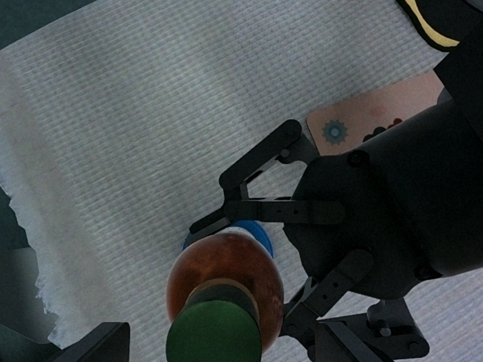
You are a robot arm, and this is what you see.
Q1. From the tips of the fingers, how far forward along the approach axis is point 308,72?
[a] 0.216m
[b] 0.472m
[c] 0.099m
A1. a

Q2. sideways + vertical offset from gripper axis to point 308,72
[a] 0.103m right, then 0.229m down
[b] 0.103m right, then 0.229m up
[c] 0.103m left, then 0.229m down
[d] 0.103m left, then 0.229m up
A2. b

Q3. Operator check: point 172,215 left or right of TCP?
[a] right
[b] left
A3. b

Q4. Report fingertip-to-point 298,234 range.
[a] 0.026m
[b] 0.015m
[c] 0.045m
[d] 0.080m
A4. d

